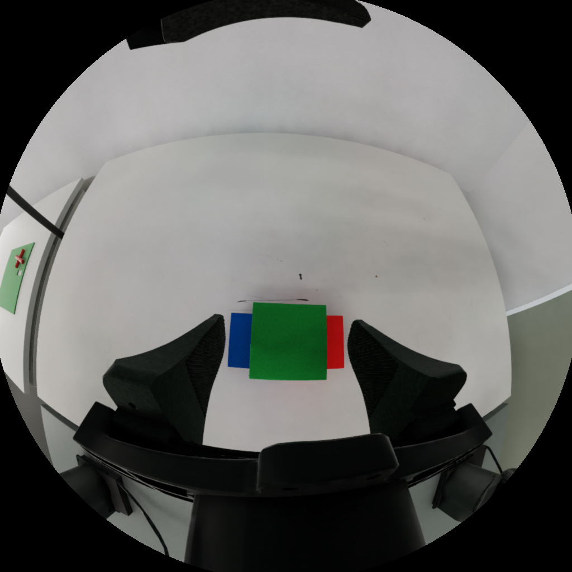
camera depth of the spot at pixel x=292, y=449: 0.8in
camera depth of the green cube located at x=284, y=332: 4.9in
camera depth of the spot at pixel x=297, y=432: 7.3in
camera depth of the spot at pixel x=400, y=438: 1.9in
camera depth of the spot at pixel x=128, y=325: 8.2in
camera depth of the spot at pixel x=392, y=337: 9.0in
